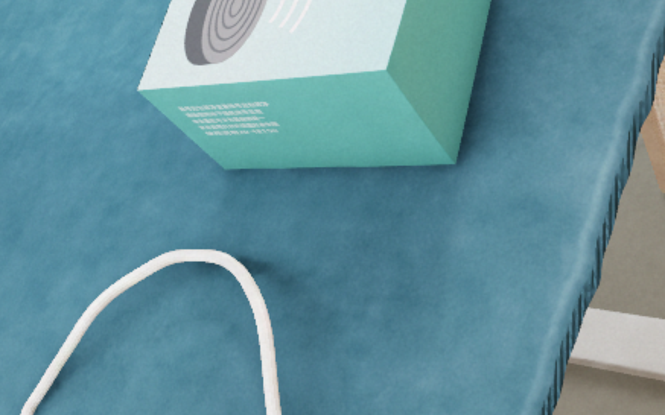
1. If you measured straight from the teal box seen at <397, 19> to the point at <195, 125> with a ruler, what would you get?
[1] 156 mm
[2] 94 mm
[1]
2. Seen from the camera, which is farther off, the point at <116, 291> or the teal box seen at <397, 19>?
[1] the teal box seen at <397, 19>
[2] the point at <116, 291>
[2]
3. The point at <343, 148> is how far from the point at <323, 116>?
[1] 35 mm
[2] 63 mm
[1]
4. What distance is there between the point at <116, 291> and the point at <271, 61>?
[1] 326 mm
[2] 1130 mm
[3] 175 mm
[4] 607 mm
[3]
